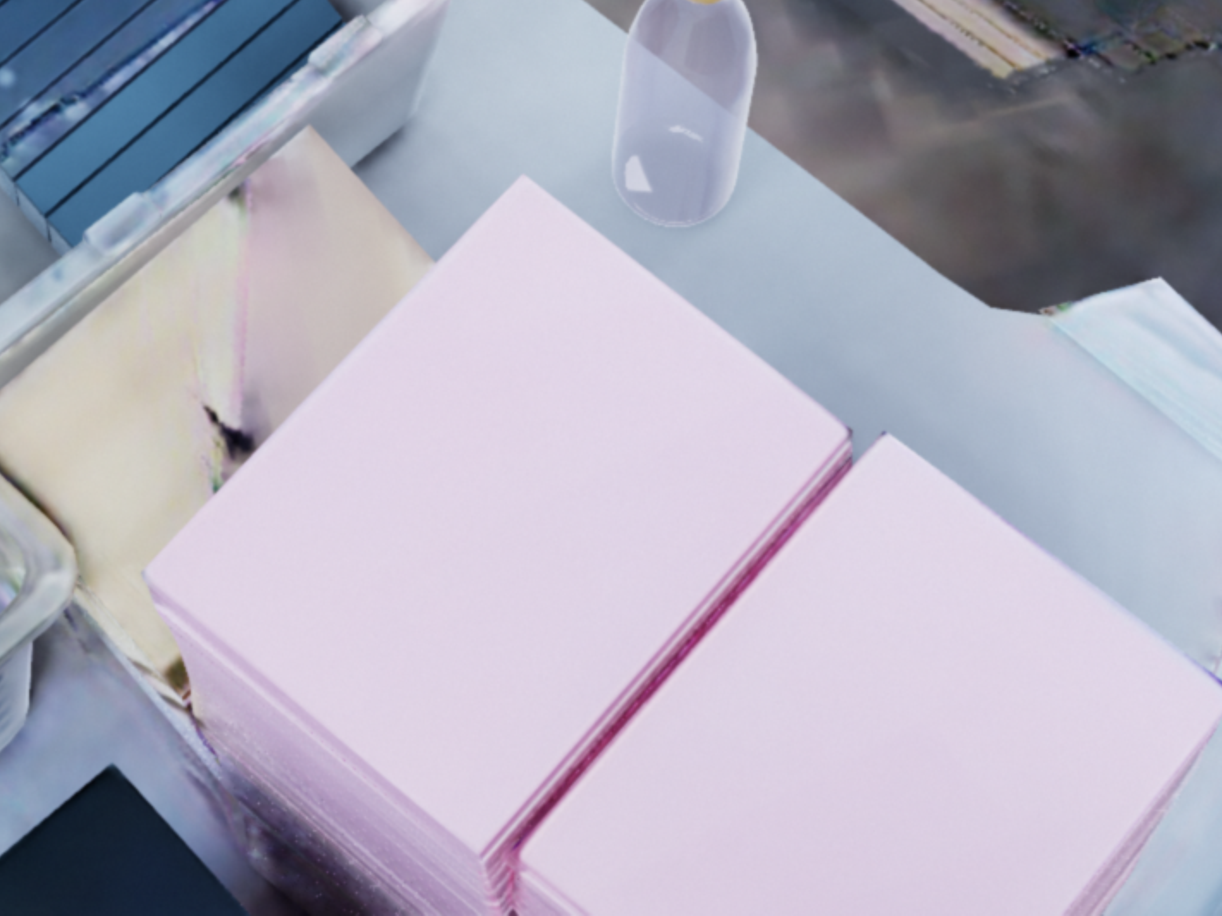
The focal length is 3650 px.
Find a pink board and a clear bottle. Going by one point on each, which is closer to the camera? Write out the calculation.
Pink board: pixel (803, 715), depth ≈ 127.8 cm
Clear bottle: pixel (702, 138), depth ≈ 170.8 cm
Depths: 127.8 < 170.8
Answer: pink board
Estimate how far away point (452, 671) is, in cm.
127.5
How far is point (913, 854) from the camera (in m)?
1.257
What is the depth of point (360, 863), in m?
1.420
